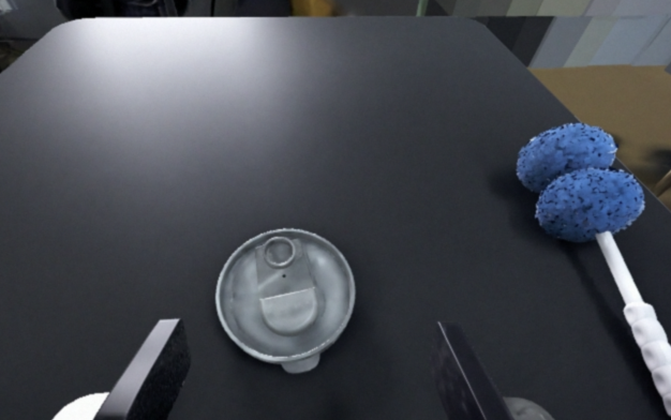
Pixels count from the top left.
Estimate the distance between the camera and the tumbler lid near (271, 311). Give it in inches. Reply in plain English.

The distance from the camera to the tumbler lid near (271, 311) comes out to 7.4 inches.

Estimate the distance between the camera and the surface at (525, 182). Give it in inches. Reply in plain English.

The distance from the camera to the surface at (525, 182) comes out to 10.6 inches.

Estimate the distance between the camera and the surface at (238, 316). Give it in inches. Reply in plain English.

The distance from the camera to the surface at (238, 316) comes out to 7.5 inches.

Estimate the distance between the camera and the surface at (421, 334). Give it in inches. Reply in plain English.

The distance from the camera to the surface at (421, 334) comes out to 7.8 inches.

Estimate the distance between the camera and the surface at (59, 346). Give it in inches. Reply in plain English.

The distance from the camera to the surface at (59, 346) comes out to 7.1 inches.

Estimate the distance between the camera and the surface at (248, 120). Give it in inches. Reply in plain English.

The distance from the camera to the surface at (248, 120) comes out to 13.6 inches.

So how far away from us is the surface at (354, 184) in this picture? Give it in inches. Reply in plain English.

The surface at (354, 184) lies at roughly 11.3 inches from the camera.

Along the viewing direction, how far away is the surface at (398, 94)? Give it in inches. Reply in plain English.

The depth at the surface at (398, 94) is 15.5 inches.

